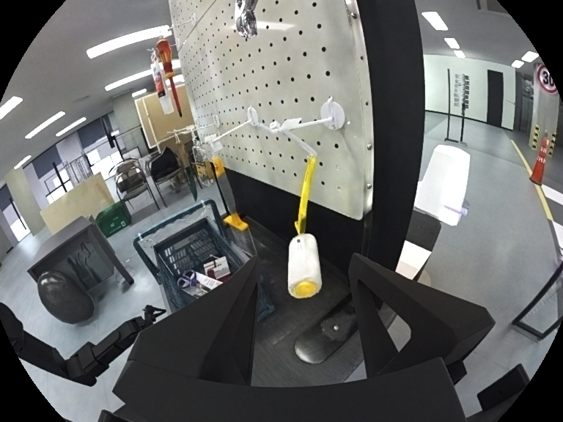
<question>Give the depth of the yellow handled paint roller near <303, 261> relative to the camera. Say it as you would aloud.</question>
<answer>two hundred thirty-seven millimetres</answer>
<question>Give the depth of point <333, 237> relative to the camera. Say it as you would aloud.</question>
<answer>four hundred twenty-five millimetres</answer>
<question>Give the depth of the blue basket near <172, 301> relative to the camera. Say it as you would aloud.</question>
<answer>three hundred eighty millimetres</answer>
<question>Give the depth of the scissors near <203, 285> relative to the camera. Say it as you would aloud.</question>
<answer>five hundred nineteen millimetres</answer>
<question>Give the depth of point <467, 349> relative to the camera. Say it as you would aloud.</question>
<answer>thirty-four millimetres</answer>
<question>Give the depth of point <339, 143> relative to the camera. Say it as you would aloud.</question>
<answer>two hundred thirty millimetres</answer>
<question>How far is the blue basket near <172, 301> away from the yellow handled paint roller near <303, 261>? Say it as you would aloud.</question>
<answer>three hundred thirty millimetres</answer>
